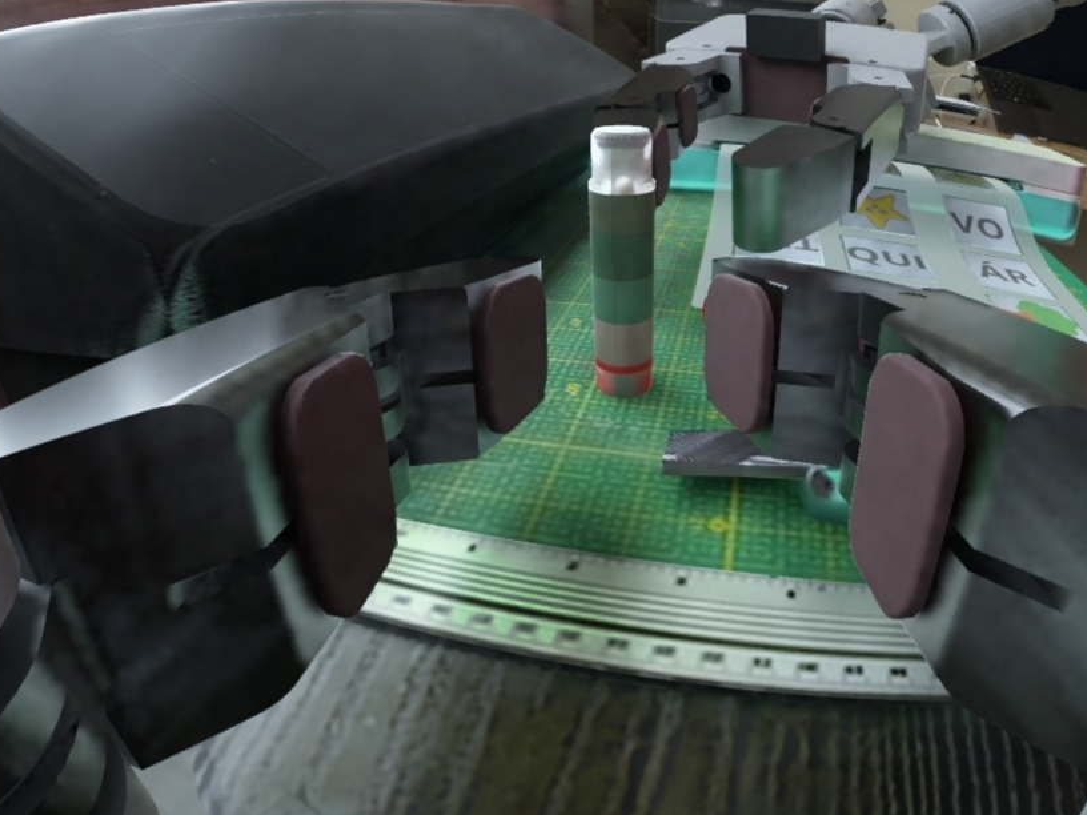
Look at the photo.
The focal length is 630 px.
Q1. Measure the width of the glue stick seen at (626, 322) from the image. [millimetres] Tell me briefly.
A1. Looks like 19mm.

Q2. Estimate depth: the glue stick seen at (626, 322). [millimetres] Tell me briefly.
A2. 190mm, roughly.

